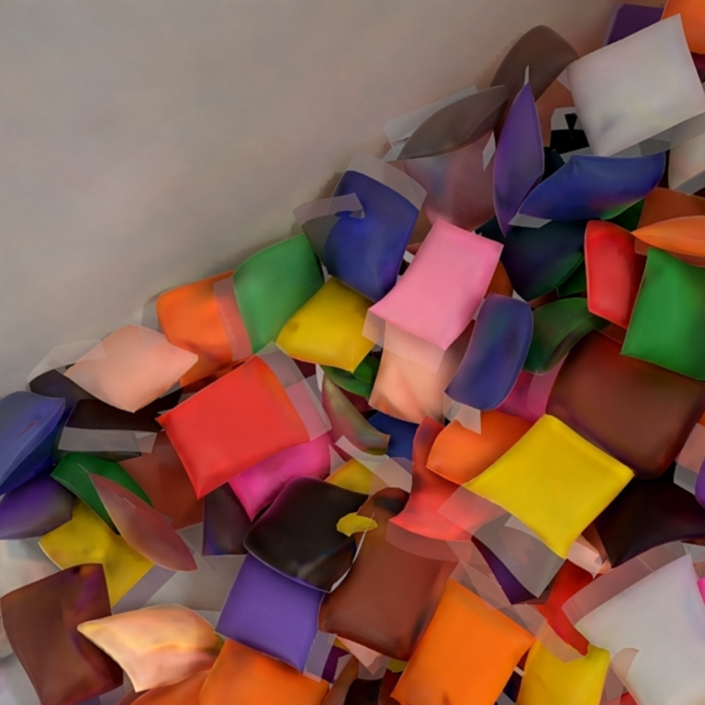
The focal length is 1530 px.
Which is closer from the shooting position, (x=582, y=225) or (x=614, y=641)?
(x=614, y=641)

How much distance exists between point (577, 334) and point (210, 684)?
231 millimetres

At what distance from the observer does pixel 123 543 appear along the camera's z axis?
0.762 meters

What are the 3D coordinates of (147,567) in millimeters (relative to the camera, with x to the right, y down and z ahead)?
(-102, 107, 762)

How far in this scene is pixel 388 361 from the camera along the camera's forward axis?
734mm

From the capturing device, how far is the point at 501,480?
651 mm

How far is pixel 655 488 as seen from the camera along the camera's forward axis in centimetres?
64.9

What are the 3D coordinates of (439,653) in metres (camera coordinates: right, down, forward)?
(0.038, 0.131, 0.666)

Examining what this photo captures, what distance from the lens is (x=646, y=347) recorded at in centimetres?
64.4

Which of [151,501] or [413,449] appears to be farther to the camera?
[151,501]

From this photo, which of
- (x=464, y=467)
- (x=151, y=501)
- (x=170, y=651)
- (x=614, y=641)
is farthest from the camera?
(x=151, y=501)

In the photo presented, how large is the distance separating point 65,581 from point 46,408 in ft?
0.283

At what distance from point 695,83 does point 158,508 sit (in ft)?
1.100

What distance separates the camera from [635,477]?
657 mm

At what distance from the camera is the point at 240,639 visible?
71.8cm

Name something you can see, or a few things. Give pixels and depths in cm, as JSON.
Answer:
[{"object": "black bag", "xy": [312, 543], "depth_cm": 69.8}, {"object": "peach bag", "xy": [179, 645], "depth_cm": 73.1}]

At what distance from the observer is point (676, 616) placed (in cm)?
62.5

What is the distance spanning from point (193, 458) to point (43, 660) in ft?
0.385
